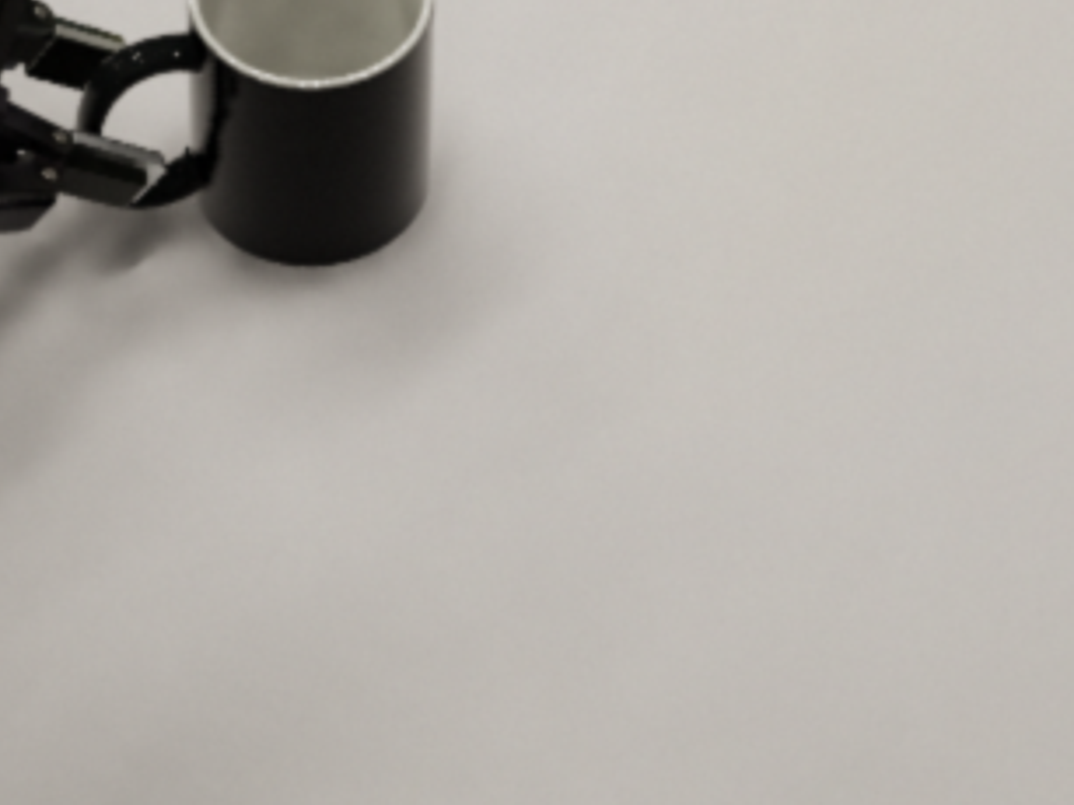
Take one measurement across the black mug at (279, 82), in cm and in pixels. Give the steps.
True span: about 11.4 cm
Edge pixels: (87, 82), (432, 82)
Span in the image = 432 - 87 = 345 px
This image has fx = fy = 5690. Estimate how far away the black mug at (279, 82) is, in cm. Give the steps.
Distance = focal length * true span / span in the image = 5690 * 11.4 / 345 = 188.0 cm
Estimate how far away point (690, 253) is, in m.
1.94
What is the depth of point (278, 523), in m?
1.85
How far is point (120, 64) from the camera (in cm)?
186.8
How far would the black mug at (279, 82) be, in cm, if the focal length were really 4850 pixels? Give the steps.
Distance = focal length * true span / span in the image = 4850 * 11.4 / 345 = 160.3 cm
